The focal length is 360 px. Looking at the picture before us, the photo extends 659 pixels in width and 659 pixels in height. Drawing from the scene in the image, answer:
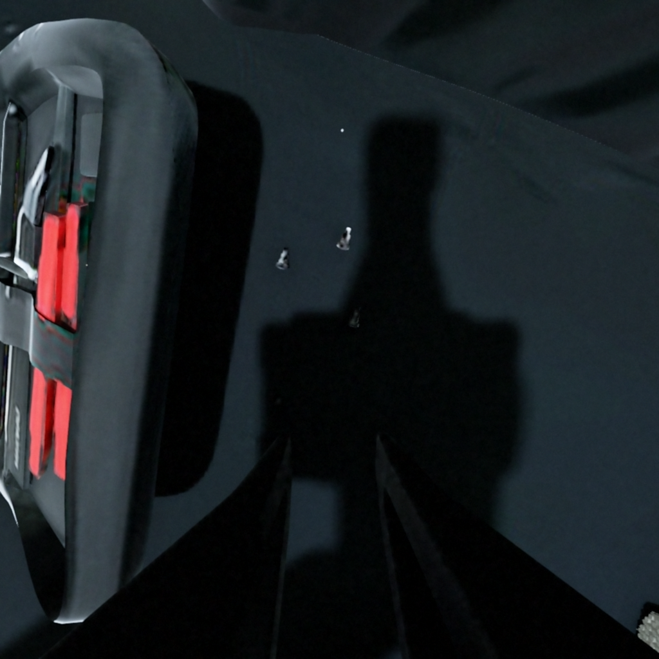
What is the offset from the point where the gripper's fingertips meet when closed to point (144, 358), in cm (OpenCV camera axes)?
(-4.9, -2.9, -1.7)

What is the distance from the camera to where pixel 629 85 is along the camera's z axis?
0.399 feet

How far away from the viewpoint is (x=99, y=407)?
3.56 inches

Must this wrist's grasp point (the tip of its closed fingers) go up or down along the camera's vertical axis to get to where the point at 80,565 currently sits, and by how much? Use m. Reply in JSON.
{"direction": "down", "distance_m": 0.027}

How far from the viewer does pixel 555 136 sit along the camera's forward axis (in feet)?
0.463

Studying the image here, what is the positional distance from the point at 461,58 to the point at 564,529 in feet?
0.671

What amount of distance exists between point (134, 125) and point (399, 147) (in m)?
0.098

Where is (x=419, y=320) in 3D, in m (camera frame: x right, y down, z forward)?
(0.038, -0.004, 0.151)

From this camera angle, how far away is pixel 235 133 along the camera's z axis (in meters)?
0.142

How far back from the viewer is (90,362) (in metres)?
0.088

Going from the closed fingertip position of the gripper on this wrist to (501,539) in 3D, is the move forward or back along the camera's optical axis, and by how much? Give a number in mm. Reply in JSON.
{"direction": "back", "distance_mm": 52}

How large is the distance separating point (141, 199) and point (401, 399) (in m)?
0.120

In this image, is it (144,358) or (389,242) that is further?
(389,242)

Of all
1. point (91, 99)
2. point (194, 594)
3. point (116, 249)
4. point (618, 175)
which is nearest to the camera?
point (194, 594)

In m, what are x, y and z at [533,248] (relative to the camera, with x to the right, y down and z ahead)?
(0.083, -0.033, 0.147)

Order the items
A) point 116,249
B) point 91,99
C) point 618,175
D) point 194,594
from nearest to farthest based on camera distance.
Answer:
point 194,594, point 116,249, point 91,99, point 618,175

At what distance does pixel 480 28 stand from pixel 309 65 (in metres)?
0.062

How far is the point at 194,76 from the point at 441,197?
0.355 ft

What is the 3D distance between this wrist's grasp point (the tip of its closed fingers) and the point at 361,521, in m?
0.075

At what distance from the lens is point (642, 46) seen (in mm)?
109

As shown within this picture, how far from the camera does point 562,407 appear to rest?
155 millimetres

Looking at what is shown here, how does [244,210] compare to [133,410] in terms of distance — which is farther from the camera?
[244,210]

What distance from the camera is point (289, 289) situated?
0.149 meters

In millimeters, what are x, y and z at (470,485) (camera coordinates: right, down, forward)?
(63, 70, 160)

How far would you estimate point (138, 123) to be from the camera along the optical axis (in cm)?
8.0

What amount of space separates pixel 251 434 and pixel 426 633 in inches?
3.92

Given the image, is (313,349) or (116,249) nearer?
(116,249)
